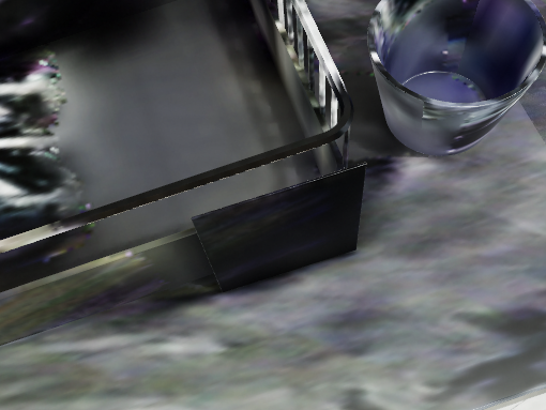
the spot at [458, 342] minus the spot at [201, 181] depth: 0.083 meters
the dish rack at pixel [97, 119] camera range: 0.576 meters
farther object (the spot at [267, 393] | the spot at [43, 56]): the spot at [43, 56]
closest between the spot at [175, 223] and the spot at [138, 251]: the spot at [138, 251]
